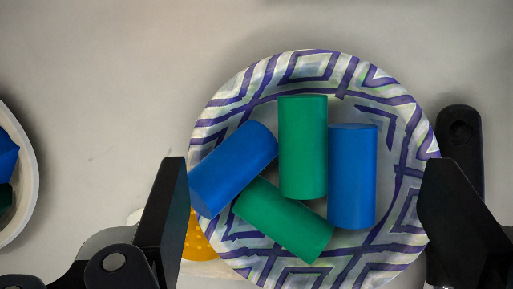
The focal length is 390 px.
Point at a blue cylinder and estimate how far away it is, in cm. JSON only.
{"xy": [347, 174], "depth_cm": 22.4}
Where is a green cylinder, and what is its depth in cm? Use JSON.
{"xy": [284, 218], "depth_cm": 23.5}
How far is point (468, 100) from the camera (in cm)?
24.5
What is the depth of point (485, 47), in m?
0.237
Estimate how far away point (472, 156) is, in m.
0.233
